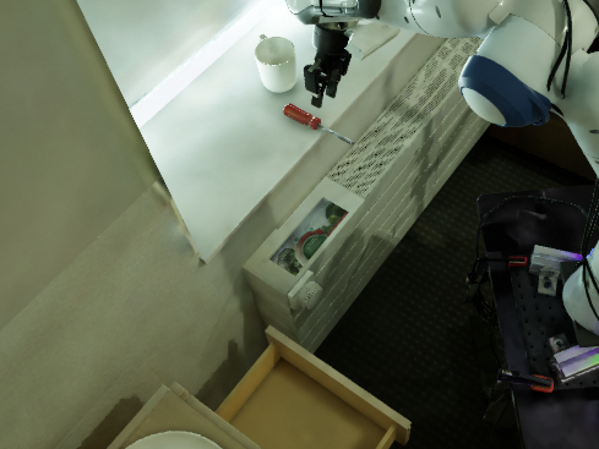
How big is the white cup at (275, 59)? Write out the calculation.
Actual size ~ 12.2 cm
Endpoints: (274, 36), (277, 91)
Size in the image = sqrt((277 - 274)**2 + (91 - 36)**2) = 55 px
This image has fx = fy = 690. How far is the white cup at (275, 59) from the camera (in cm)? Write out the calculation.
Distance = focal length * actual size / size in the image = 690 * 12.2 / 55 = 153.1 cm
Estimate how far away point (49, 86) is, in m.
0.850
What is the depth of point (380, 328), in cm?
212.2
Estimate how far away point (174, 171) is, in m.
1.480
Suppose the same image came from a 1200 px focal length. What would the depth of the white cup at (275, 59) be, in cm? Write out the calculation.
Distance = focal length * actual size / size in the image = 1200 * 12.2 / 55 = 266.2 cm
